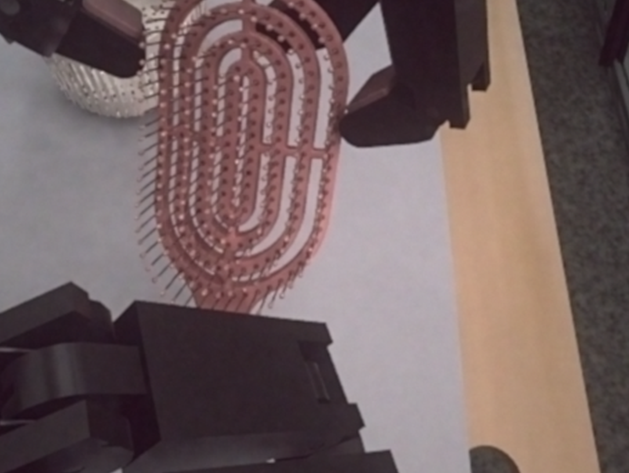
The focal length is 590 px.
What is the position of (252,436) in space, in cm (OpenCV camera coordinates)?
(-1.2, 4.0, 11.9)

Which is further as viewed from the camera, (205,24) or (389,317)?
(389,317)

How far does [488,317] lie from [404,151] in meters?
0.160

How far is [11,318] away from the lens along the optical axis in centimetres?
10.3

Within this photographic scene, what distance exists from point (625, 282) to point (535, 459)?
90.8 cm

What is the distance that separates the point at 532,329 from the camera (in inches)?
20.03

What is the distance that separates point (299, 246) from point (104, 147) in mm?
194

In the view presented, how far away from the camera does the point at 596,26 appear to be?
146.4 centimetres

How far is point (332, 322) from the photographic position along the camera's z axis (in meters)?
0.474

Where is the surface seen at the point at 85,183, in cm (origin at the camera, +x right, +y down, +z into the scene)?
(-19.7, -4.6, 49.6)

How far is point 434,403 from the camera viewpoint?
1.507 ft

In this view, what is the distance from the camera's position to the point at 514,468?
1.561 ft

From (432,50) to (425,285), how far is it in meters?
0.339

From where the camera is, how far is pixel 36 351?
0.101m

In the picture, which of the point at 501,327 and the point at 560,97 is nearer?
the point at 501,327

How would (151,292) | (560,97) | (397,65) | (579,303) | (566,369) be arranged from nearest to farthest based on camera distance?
1. (397,65)
2. (151,292)
3. (566,369)
4. (579,303)
5. (560,97)

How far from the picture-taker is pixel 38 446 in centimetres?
9.1

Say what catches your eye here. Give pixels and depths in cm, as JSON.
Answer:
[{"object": "pink hairbrush", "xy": [235, 267], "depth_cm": 22.9}]
